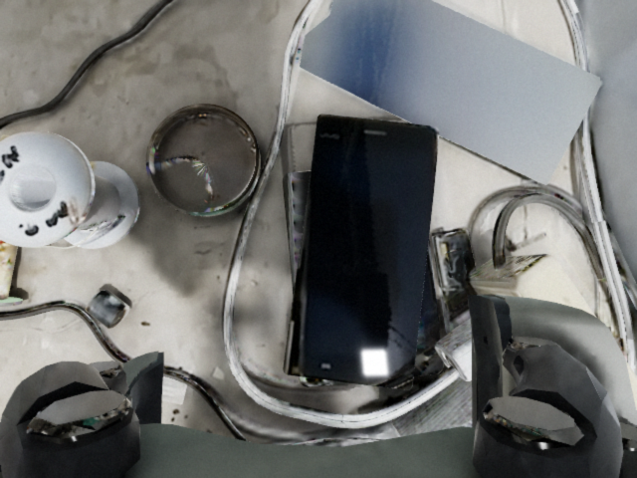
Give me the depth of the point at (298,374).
164 mm.
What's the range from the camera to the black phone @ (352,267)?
168 mm.
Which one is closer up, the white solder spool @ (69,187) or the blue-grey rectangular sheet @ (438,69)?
The white solder spool.
